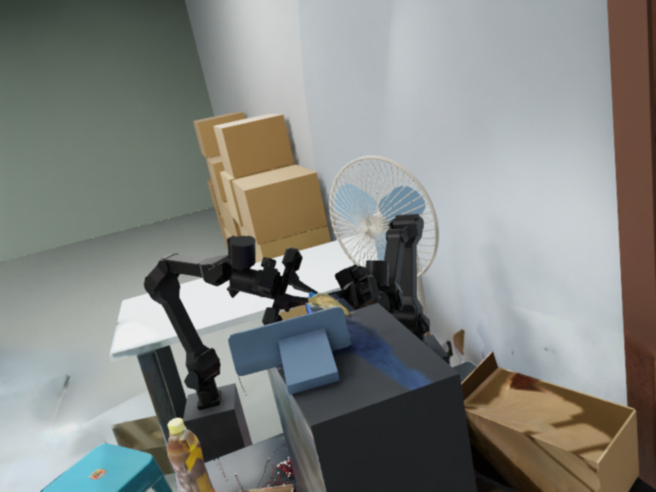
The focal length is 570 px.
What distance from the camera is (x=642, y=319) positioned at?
1.19m

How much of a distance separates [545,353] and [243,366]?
40.24 inches

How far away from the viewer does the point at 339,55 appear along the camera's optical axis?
2523 millimetres

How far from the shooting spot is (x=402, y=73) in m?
1.97

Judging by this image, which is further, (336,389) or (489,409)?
(489,409)

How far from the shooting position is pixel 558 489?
3.209 ft

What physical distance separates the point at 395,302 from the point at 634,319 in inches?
20.78

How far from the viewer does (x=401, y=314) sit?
61.51 inches

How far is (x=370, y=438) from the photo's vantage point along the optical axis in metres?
0.78

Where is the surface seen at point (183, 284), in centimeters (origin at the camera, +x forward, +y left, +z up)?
(263.0, 66.7, -17.9)

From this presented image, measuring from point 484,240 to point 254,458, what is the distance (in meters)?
0.93

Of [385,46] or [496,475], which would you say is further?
[385,46]

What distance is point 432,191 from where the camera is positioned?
6.578 feet

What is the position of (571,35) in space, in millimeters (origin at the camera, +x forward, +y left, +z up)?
(1181, -504, 435)

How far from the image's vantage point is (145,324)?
225.1 cm

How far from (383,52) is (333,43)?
55.0 cm

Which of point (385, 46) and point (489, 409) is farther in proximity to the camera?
point (385, 46)

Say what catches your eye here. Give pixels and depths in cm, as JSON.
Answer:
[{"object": "phone stand", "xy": [307, 353], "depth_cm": 87.9}, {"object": "blue-grey rectangular panel", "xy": [253, 360], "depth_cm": 91.1}, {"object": "tea bottle", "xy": [179, 457], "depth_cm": 110.7}]
